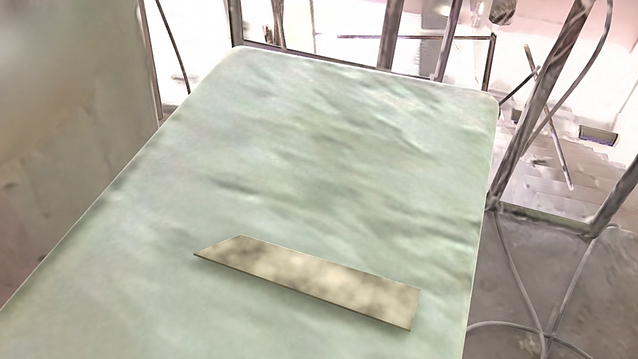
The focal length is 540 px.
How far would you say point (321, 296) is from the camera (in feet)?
0.456

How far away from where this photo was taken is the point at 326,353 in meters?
0.131

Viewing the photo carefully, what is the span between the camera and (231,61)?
0.713ft

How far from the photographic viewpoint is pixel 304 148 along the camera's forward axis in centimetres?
18.2

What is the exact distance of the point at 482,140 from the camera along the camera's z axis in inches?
7.57

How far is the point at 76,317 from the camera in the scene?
0.434 feet

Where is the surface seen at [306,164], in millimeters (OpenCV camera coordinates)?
(-4, -5, 177)

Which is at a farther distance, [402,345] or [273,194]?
[273,194]

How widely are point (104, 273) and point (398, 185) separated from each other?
0.090m

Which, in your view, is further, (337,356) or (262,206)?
(262,206)

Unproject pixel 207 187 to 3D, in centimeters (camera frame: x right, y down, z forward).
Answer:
(-3.4, 0.3, 16.6)

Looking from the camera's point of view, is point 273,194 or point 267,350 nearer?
point 267,350

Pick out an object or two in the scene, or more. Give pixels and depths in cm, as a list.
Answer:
- flat beige strip [355,295]: 14.0 cm

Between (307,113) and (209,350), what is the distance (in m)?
0.096

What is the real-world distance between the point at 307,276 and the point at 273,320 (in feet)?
0.049

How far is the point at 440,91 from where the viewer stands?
21.2 centimetres

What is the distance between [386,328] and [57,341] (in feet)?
0.260

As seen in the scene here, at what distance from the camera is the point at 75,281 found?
139 millimetres
